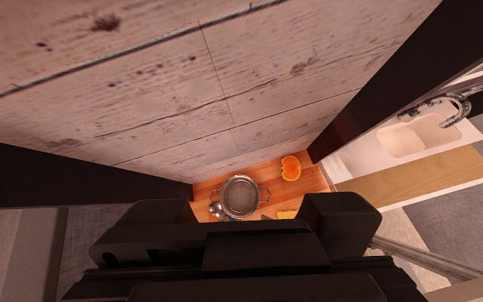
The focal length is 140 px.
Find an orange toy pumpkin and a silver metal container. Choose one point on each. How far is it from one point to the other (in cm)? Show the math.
Orange toy pumpkin: pixel (291, 161), depth ≈ 35.1 cm
Silver metal container: pixel (244, 192), depth ≈ 36.5 cm
Offset across the image ≈ 14.3 cm
Depth offset = 36.5 - 35.1 = 1.4 cm
Straight-line distance = √(offset across the image² + depth offset²) = √(14.3² + 1.4²) = 14.4 cm
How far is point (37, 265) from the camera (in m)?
0.162
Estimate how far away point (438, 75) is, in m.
0.106
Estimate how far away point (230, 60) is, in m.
0.092
